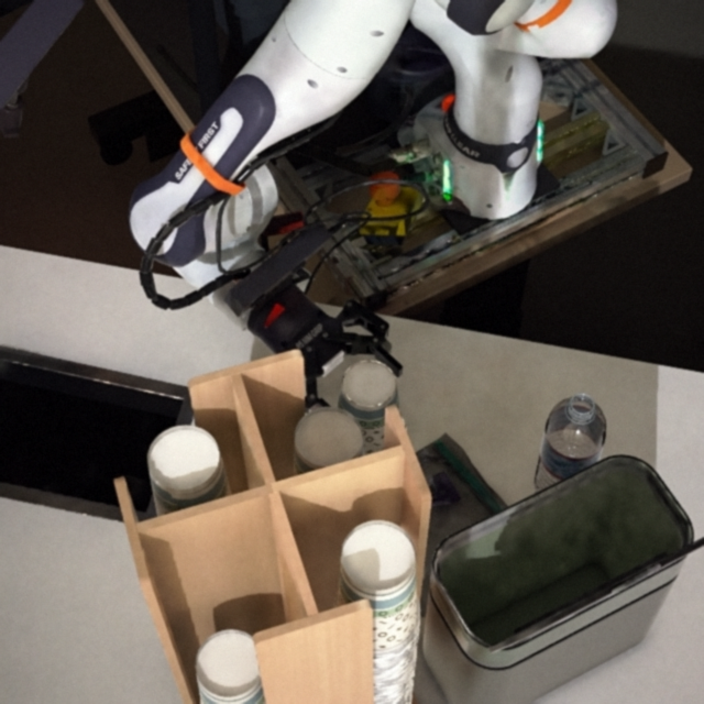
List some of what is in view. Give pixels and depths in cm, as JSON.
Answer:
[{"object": "steel bin", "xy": [561, 574], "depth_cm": 143.7}, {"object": "paper cup", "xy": [362, 562], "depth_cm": 99.8}]

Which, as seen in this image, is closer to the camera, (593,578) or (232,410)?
(232,410)

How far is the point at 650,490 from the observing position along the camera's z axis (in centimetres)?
128.4

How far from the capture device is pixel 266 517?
102.3cm

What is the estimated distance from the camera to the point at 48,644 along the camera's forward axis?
4.636ft

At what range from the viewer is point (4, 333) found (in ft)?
5.333

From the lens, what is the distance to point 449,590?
4.327 feet

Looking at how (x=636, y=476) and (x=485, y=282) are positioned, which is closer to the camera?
(x=636, y=476)

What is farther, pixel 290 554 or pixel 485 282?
pixel 485 282

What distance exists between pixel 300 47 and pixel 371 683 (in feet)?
1.960

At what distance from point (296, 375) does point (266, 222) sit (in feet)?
1.548

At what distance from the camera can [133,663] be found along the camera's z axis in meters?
1.401

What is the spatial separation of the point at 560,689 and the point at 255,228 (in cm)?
60.3

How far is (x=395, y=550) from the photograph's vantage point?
100.3cm

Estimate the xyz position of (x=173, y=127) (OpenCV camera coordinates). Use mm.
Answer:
(-362, -456, 2671)

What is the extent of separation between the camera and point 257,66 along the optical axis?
1.300m

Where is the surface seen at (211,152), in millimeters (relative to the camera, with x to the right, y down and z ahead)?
(-142, -202, 1334)

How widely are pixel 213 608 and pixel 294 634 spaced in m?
0.214
